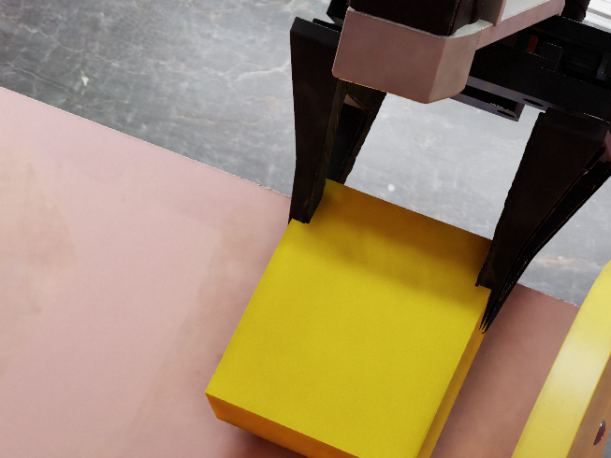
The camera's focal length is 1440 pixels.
the yellow cleaning sponge seen at (x=319, y=358) z distance from camera = 45.7 cm
the spot at (x=478, y=280) camera range = 46.1 cm
the spot at (x=538, y=198) to the spot at (x=603, y=309) straight line = 8.0 cm
est. distance the yellow cleaning sponge seen at (x=319, y=358) to the spot at (x=215, y=348) = 5.6 cm
